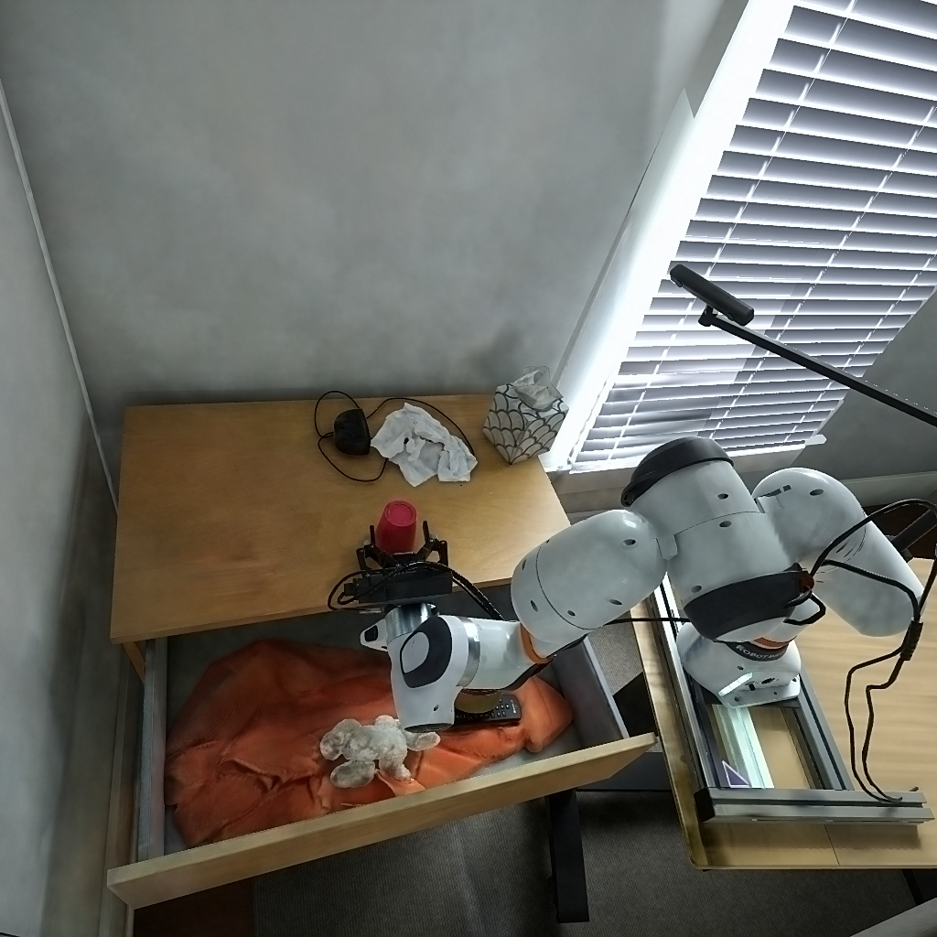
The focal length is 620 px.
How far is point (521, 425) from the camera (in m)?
1.23
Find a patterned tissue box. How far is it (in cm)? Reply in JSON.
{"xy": [533, 397], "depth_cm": 122.9}
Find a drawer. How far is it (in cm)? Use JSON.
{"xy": [168, 666], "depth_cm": 109.6}
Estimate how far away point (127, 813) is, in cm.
132.5
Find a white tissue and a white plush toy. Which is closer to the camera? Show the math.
White tissue: at (426, 455), depth ≈ 124.7 cm
White plush toy: at (360, 771), depth ≈ 95.7 cm
Comparison: 95.7 < 124.7
Closer: white plush toy
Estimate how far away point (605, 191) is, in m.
1.17
